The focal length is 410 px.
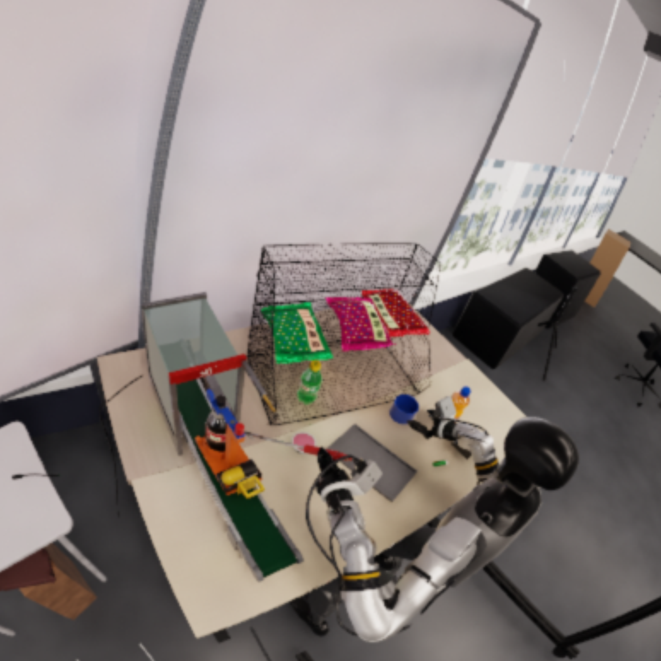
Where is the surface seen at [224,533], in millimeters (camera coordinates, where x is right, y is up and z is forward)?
(-237, -470, 839)

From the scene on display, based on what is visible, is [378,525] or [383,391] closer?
[378,525]

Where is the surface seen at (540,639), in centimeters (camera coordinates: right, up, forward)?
(91.6, -145.3, 132.5)

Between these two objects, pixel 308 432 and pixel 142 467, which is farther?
pixel 308 432

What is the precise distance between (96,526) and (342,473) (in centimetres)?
130.4

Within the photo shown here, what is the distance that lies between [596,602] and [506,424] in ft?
4.42

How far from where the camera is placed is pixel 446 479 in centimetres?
107.4

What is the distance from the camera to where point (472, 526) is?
64.7 cm

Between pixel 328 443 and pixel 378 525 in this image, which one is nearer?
pixel 378 525

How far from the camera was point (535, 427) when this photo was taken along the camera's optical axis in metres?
0.60

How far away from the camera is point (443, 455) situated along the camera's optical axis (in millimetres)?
1136

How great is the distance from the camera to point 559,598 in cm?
148.7

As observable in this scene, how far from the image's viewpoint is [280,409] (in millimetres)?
1147

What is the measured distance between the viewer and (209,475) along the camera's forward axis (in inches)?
34.01

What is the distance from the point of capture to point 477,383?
1.40 metres

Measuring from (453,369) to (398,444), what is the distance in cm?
42.2

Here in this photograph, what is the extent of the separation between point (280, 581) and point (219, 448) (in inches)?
13.11
